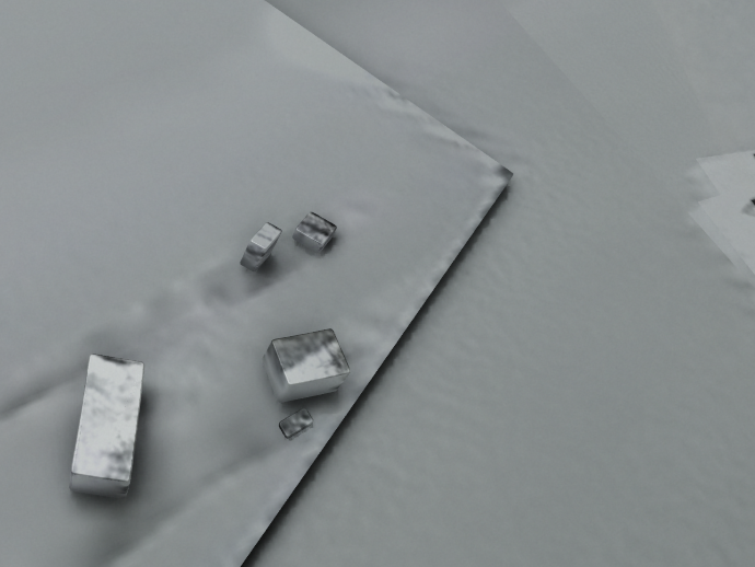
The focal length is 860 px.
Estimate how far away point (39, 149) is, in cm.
37.9
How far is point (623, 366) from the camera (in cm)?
38.6
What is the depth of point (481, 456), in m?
0.348
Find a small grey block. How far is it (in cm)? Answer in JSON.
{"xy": [317, 230], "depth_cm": 37.5}
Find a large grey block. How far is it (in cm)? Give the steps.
Position in the image: (117, 408)
Endpoints: (97, 494), (119, 358)
Span in pixels = sqrt((119 - 97)**2 + (494 - 358)**2) = 138 px
Physical span ~ 4.7 cm
Depth = focal length * physical span / span in pixels = 860 * 4.7 / 138 = 29.3 cm
